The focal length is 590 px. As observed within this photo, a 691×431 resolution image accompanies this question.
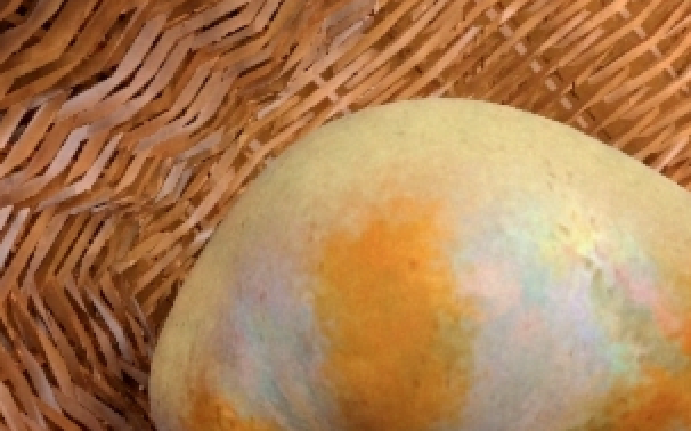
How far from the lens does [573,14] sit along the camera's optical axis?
0.542 ft

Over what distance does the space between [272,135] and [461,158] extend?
9.1 centimetres

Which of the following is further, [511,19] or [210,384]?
[511,19]

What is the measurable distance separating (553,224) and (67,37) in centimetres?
7.2

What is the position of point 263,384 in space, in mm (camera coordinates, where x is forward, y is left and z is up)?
(81, 12, -24)

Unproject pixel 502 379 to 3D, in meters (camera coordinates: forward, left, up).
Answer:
(0.068, -0.017, -0.019)

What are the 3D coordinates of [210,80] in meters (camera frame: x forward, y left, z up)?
(0.126, 0.029, 0.029)

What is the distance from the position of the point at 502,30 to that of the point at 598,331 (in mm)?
110

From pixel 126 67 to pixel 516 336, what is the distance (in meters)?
0.077

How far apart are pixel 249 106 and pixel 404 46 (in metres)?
0.044

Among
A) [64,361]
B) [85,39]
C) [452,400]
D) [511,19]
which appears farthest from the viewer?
[511,19]

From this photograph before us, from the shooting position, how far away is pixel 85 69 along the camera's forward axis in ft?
0.310

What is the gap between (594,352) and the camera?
71mm

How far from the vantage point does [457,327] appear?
66mm

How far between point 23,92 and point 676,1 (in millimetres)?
160

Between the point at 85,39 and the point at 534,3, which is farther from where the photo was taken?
the point at 534,3

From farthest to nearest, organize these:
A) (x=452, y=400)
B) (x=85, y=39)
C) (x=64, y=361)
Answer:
(x=64, y=361) → (x=85, y=39) → (x=452, y=400)

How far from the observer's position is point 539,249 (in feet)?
0.229

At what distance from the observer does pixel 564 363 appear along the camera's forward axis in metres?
0.070

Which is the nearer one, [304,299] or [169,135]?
[304,299]

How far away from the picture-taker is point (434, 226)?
68 mm

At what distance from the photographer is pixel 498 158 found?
74 millimetres

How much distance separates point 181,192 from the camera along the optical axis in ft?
0.503
